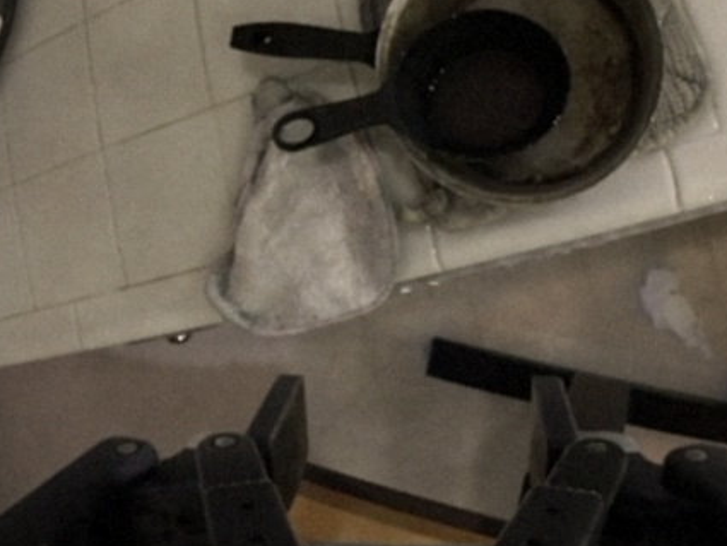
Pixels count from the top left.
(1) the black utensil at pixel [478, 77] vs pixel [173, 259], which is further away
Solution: pixel [173, 259]
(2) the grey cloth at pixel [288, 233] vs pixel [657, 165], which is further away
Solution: grey cloth at pixel [288, 233]
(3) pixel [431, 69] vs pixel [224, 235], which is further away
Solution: pixel [224, 235]
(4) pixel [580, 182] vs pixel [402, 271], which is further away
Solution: pixel [402, 271]
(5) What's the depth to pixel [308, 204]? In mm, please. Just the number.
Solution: 502
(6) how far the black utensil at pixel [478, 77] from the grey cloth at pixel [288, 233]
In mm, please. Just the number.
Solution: 159
